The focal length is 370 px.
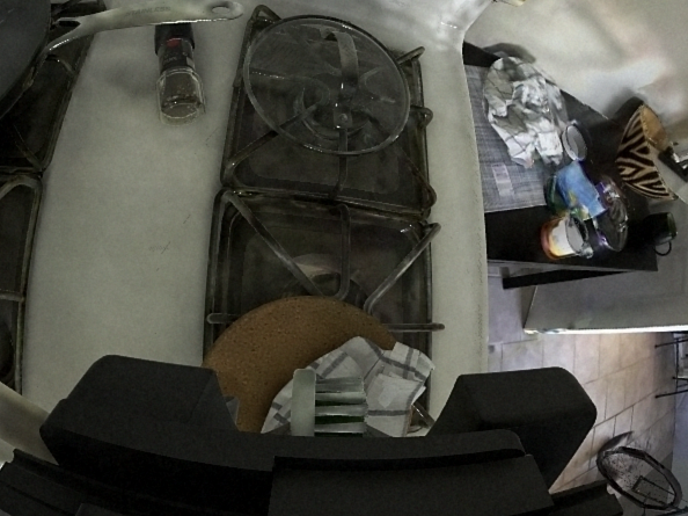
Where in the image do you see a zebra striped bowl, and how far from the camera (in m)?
(641, 124), 0.724 m

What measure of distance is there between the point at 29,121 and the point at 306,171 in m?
0.305

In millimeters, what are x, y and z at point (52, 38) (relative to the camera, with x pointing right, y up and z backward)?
(-337, 253, -279)

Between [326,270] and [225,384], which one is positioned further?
[326,270]

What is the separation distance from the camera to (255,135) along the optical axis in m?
0.350

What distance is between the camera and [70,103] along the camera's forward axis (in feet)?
0.884

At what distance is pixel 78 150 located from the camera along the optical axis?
10.62 inches

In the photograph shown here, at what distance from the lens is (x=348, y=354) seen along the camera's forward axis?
258mm

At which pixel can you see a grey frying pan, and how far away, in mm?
[8,24], 206 mm

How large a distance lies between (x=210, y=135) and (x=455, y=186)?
0.272 meters

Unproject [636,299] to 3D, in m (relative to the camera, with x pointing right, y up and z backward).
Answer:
(1.116, -0.169, -1.097)

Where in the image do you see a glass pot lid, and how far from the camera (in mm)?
(345, 99), 298 mm

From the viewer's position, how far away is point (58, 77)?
10.87 inches

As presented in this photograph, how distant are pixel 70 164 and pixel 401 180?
1.124 feet

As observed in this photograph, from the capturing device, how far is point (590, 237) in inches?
30.25

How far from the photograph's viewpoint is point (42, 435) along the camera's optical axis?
32mm

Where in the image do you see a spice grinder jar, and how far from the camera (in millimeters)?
(175, 102), 268 millimeters

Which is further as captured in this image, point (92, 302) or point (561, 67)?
point (561, 67)

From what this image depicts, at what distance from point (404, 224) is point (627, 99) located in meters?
1.036

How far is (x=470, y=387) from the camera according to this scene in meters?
0.045

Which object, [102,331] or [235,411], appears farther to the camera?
[102,331]
